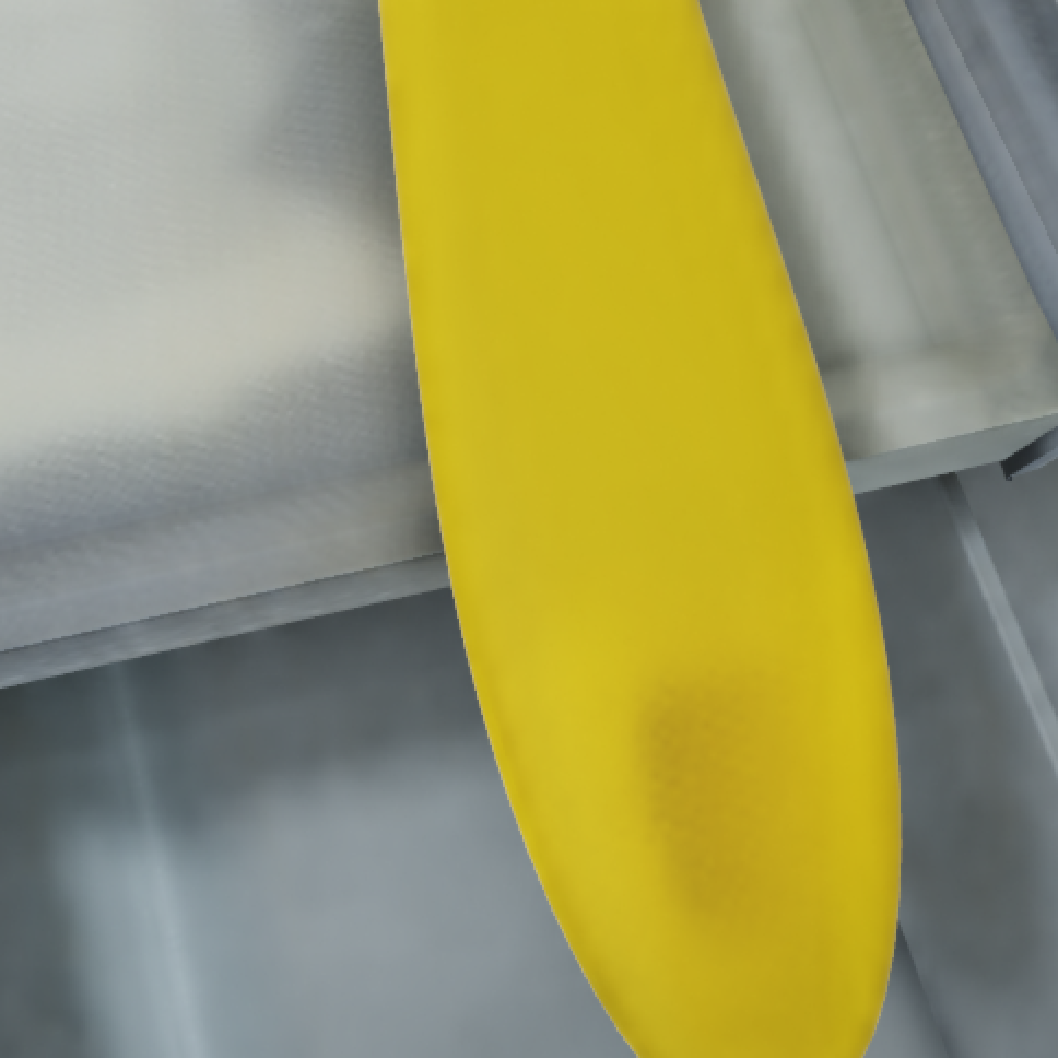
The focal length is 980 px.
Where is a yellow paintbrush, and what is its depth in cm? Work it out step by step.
Position in the image: (645, 586)
Opposite edges: (450, 585), (854, 504)
Size in the image = sqrt((854 - 450)^2 + (585 - 504)^2) = 412 px
Physical size: about 2.1 cm
Depth = focal length * physical size / size in the image = 980 * 2.1 / 412 = 5.0 cm
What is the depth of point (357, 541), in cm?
6.5
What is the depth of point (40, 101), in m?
0.076
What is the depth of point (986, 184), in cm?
7.1
